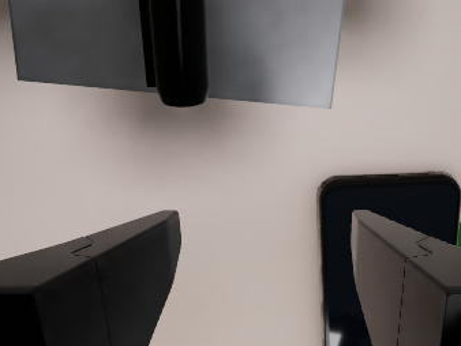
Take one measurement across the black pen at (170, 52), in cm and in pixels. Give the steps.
True span ≈ 1.3 cm
Edge pixels: (143, 54), (208, 51)
Apparent span = √((208 - 143)² + (54 - 51)²) = 65 px
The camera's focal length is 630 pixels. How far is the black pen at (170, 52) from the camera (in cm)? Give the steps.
Depth = focal length × true span / apparent span = 630 × 1.3 / 65 = 12.6 cm
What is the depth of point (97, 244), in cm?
12.2
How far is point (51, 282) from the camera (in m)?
0.10
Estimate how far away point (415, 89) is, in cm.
30.4
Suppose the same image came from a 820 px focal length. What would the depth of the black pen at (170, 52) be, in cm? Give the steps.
Depth = focal length × true span / apparent span = 820 × 1.3 / 65 = 16.4 cm
